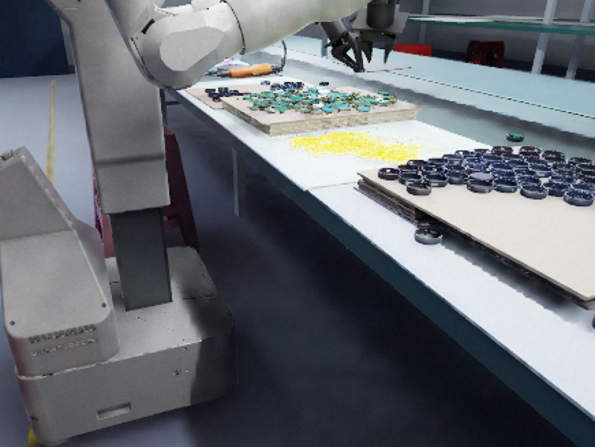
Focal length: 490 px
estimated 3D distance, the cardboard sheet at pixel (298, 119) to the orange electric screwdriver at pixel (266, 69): 2.6 feet
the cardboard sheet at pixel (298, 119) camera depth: 3.2 feet
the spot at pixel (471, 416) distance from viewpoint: 4.1 feet
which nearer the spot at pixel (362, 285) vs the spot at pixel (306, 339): The spot at pixel (306, 339)
